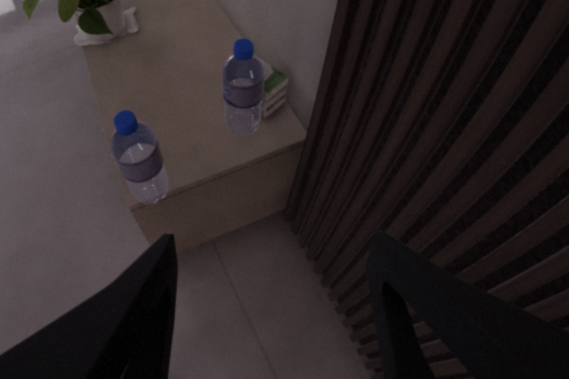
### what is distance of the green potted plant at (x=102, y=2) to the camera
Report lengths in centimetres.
around 81.9 centimeters

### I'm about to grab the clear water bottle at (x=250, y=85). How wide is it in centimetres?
around 6.4 centimeters

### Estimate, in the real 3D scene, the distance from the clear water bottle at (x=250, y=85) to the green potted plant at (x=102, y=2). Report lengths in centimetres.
around 46.6 centimeters

